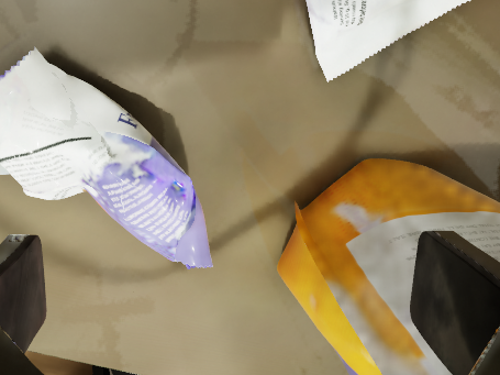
Measure the sideways offset of point 492,241 from the jaws.
It's 12.6 centimeters to the right.
Checking alignment with point 44,256: does the arm go left or right?
Left for point 44,256.
how far do I still have to push forward to be even with point 44,256
Looks like 11.5 centimeters.
How far ahead, along the approach direction, is point 492,241 from the gripper fingers?
Around 10.1 centimeters forward.
quick one: wrist camera frame, up or down for the fingers to point at point 44,256
Down, in its own frame.
